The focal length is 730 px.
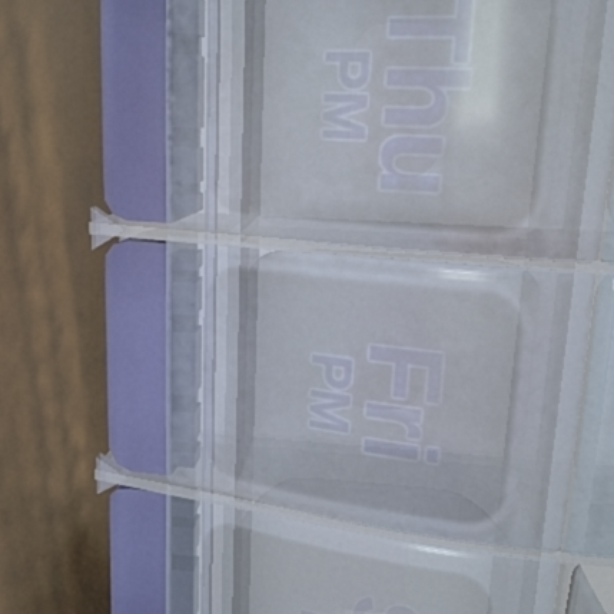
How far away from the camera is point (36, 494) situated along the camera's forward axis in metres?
0.114

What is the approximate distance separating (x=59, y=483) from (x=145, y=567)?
0.025m

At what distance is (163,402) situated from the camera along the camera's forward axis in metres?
0.090

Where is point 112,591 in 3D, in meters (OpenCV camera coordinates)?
(-0.027, 0.039, 0.099)

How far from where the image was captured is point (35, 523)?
11.5 centimetres

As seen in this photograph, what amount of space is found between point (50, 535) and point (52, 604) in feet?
0.041

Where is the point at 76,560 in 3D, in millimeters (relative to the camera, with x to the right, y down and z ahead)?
(-37, 40, 116)

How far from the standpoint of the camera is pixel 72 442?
0.365ft

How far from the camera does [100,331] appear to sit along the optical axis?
0.349ft

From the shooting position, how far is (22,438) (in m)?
0.112

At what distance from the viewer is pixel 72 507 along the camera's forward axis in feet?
0.374

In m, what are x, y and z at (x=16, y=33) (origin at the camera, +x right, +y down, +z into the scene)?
(-0.040, -0.037, 0.097)

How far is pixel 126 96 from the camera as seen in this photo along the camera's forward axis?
8.1cm

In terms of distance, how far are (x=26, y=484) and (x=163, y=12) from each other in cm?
7.5

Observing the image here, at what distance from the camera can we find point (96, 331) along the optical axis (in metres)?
0.107

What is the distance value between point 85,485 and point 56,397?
0.015 m
